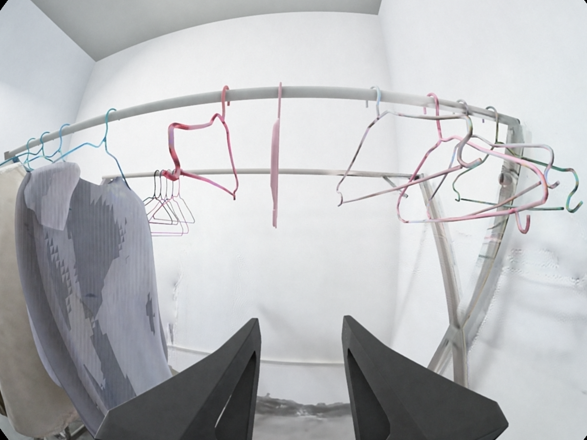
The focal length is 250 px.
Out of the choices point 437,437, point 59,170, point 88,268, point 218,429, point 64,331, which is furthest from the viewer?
point 88,268

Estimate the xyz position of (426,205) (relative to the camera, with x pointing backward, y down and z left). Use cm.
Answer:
(-78.8, -5.0, -46.3)

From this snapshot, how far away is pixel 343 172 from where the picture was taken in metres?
0.837

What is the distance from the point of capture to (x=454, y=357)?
52.4 cm

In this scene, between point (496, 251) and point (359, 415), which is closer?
point (359, 415)

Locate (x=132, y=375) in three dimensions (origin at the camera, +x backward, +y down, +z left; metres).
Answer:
(-0.358, 0.309, 0.322)

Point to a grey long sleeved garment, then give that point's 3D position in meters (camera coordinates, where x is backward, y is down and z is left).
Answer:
(78,266), at (-0.287, 0.073, 0.339)

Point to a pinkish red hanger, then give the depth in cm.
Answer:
(191,127), 22.9 cm

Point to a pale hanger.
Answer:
(467, 165)

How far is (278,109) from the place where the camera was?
1.155ft

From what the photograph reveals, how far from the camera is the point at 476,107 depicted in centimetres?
34.2

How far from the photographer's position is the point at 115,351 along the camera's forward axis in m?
0.334

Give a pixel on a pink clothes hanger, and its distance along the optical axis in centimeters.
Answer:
(275, 143), 14.9 centimeters

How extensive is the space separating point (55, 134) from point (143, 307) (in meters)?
0.483

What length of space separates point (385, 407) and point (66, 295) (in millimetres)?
425

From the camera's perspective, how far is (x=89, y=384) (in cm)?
22.0

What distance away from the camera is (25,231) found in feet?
0.615

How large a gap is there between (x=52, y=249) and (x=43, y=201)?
0.248 feet

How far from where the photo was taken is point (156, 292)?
1.675 ft

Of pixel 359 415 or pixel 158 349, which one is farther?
pixel 158 349

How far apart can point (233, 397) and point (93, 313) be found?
39.2cm

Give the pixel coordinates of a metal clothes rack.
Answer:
(489, 256)
